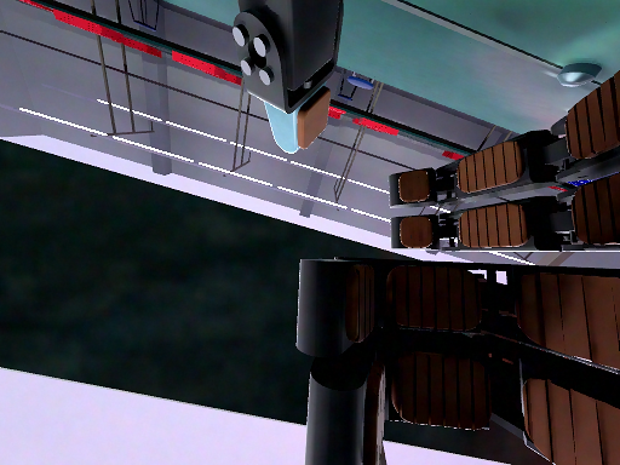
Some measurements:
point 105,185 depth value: 456 millimeters
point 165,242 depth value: 362 millimeters
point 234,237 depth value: 432 millimeters
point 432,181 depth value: 112 millimeters
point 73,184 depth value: 426 millimeters
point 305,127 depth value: 76 millimeters
